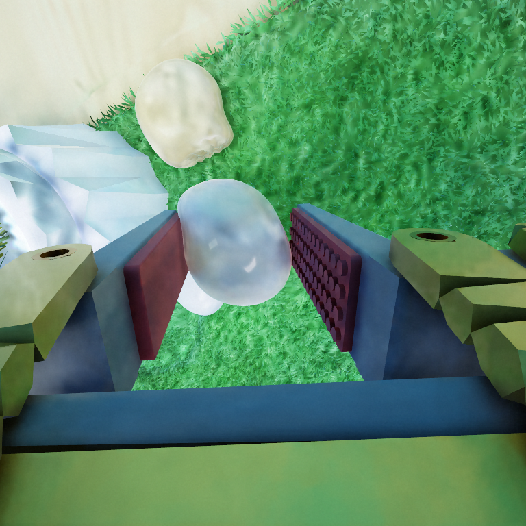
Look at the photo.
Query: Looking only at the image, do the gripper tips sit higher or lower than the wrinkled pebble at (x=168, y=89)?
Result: In the image, the gripper tips appear lower than the wrinkled pebble at (x=168, y=89).
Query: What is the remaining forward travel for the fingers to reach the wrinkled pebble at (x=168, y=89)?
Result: Approximately 0.025 m.
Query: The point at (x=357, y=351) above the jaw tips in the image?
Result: No.
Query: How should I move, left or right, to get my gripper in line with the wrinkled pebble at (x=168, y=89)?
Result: Going by the photo, left.
